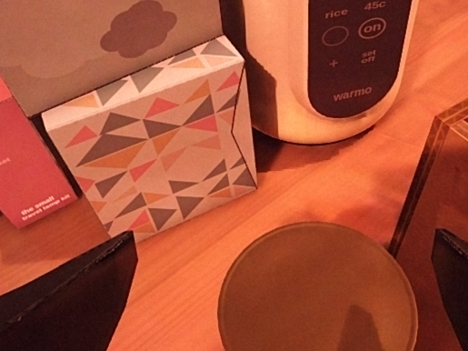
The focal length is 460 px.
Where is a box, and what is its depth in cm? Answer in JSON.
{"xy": [27, 183], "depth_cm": 31.5}
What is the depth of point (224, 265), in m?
0.31
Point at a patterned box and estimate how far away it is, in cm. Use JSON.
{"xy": [197, 145], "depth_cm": 28.7}
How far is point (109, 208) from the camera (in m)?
0.29
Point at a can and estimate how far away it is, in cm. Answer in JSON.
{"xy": [299, 284], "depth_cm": 16.3}
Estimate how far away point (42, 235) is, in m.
0.33
